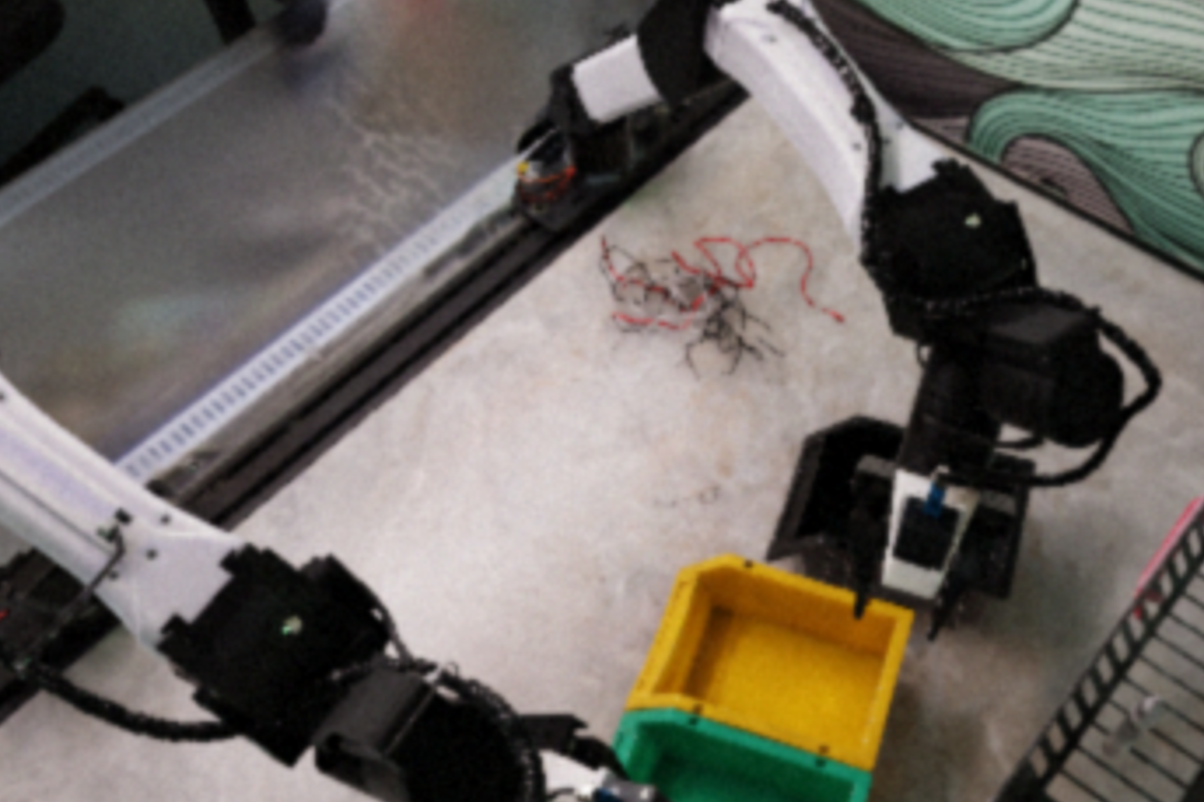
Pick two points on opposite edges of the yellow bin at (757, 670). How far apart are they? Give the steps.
Actual size ≈ 18.1 cm
Edge pixels: (659, 626), (891, 688)
Size in the image = √((891 - 659)² + (688 - 626)²) = 240 px
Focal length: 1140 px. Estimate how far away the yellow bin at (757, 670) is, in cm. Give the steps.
Distance = focal length · actual size / size in the image = 1140 · 18.1 / 240 = 86.0 cm
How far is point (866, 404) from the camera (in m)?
0.995
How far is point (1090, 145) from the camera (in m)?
1.122
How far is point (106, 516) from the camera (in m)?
0.521
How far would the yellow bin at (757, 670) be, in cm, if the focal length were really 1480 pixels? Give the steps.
Distance = focal length · actual size / size in the image = 1480 · 18.1 / 240 = 111.6 cm
